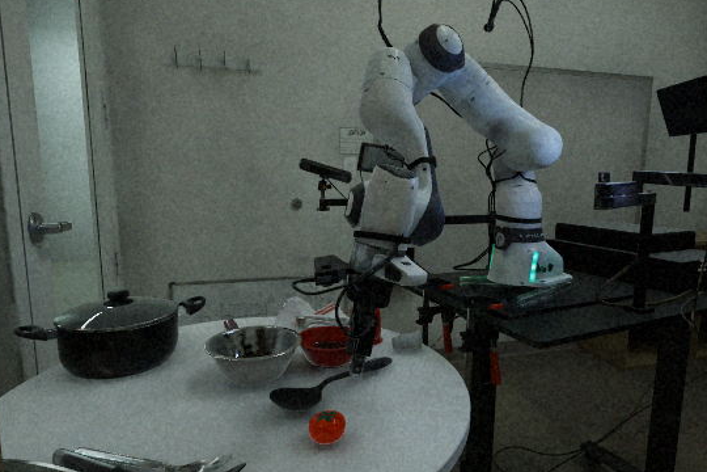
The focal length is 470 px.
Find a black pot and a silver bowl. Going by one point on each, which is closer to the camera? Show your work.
Black pot: at (105, 349), depth ≈ 95.0 cm
Silver bowl: at (274, 338), depth ≈ 107.4 cm
Comparison: 95.0 < 107.4
Closer: black pot
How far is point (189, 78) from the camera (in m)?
2.218
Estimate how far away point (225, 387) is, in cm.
94.5
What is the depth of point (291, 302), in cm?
128.2
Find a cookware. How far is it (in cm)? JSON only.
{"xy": [131, 310], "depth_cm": 102.0}
